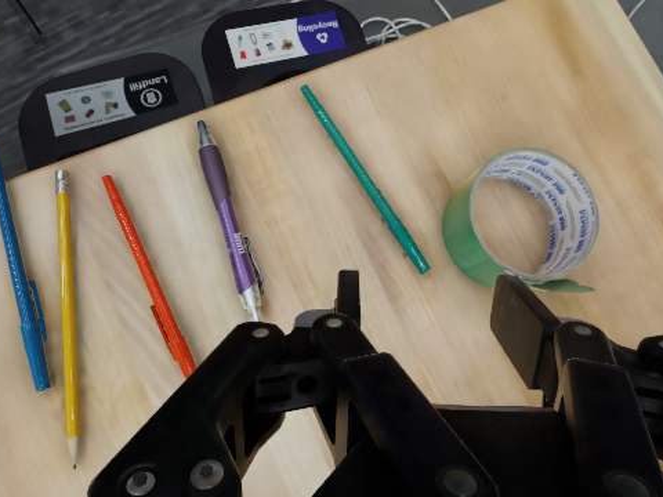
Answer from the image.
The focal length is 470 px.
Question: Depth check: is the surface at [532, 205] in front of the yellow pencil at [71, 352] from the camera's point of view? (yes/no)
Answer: No.

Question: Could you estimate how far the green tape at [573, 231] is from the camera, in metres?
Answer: 0.304 m.

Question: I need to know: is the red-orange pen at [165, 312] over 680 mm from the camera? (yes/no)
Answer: No.

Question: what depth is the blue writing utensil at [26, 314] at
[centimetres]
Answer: It's about 27.6 cm away.

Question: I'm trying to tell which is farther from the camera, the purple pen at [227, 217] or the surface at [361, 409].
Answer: The farther one is the purple pen at [227, 217].

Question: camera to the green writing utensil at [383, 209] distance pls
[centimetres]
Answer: That's 31.2 cm.

